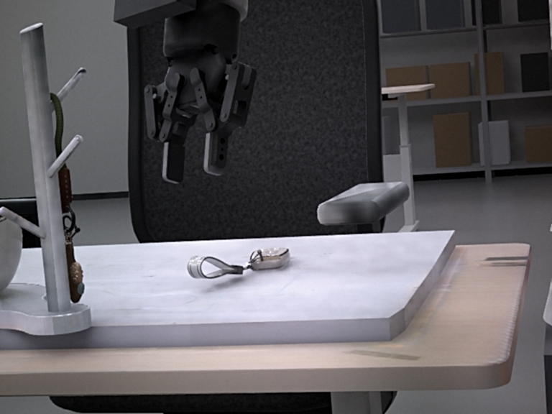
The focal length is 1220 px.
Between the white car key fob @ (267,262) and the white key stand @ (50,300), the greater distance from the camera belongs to the white car key fob.
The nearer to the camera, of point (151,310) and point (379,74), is point (151,310).
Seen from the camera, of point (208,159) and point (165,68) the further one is point (165,68).
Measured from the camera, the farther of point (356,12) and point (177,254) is point (356,12).
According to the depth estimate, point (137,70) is 7.3 feet from the camera.
